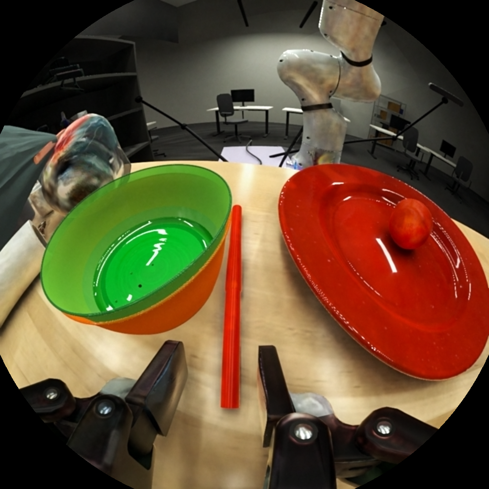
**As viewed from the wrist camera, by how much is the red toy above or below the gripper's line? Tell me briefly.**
Offset is 5.7 cm up.

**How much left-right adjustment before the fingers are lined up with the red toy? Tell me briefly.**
Just about 13.9 cm to the right.

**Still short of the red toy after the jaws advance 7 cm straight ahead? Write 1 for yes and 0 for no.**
0

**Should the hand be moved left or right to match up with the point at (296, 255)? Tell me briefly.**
Right, as far as I can tell.

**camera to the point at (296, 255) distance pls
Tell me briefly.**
9.8 cm, roughly.

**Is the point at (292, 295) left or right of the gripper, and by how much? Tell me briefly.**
Something like 4.0 cm to the right.

